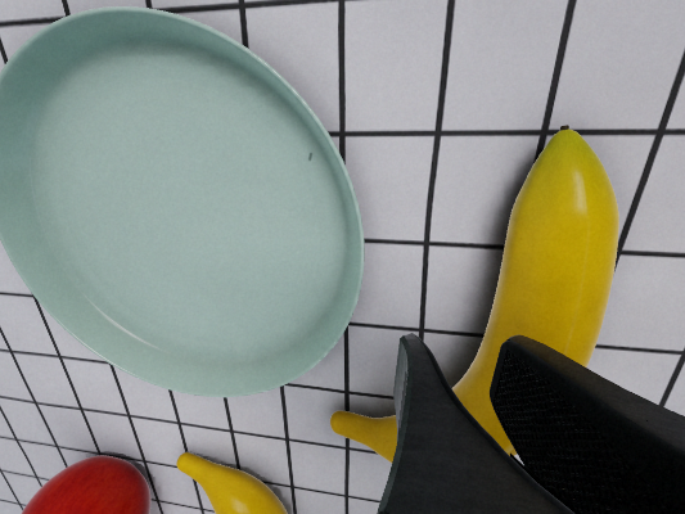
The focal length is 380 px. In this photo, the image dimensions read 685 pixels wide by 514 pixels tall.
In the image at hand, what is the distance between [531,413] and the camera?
0.318 feet

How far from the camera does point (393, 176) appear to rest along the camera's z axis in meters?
0.167

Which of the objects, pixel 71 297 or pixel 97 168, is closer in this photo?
pixel 97 168

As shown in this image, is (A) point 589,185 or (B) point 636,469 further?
(A) point 589,185

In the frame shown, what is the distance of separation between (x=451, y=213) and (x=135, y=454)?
0.292 metres

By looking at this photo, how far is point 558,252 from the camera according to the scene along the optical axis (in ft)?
0.444

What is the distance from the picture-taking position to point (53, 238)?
20.4cm

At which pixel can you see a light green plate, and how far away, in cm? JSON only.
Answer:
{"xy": [134, 139], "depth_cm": 17.4}

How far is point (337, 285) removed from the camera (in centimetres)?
18.7

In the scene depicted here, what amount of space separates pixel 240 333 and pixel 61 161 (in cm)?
12.7

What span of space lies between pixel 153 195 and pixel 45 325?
13.9 centimetres

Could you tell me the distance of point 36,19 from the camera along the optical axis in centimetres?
16.1

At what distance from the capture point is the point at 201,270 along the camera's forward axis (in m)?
0.199

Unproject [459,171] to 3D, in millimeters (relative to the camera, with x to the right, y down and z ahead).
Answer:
(49, -36, 162)

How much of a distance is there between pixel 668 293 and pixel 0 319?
0.379m

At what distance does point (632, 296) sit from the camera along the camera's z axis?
6.78 inches

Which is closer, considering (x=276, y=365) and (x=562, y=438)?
(x=562, y=438)

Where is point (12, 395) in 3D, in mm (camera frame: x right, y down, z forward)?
(-252, 106, 280)
